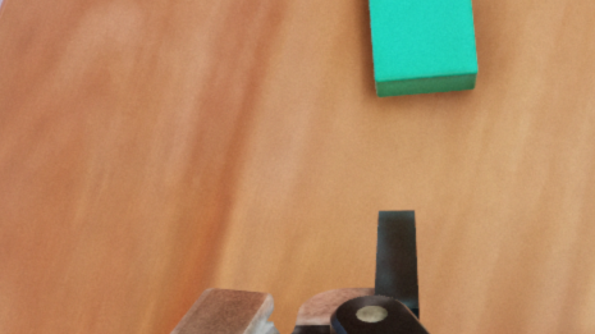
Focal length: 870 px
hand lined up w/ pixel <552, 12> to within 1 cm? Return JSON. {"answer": false}
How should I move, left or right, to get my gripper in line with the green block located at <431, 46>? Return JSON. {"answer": "left"}
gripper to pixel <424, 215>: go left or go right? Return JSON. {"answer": "left"}
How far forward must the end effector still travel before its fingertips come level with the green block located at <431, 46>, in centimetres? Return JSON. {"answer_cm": 9.5}
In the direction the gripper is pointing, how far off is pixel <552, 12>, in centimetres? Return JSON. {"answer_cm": 11.5}
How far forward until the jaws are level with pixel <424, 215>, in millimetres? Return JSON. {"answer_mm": 78}
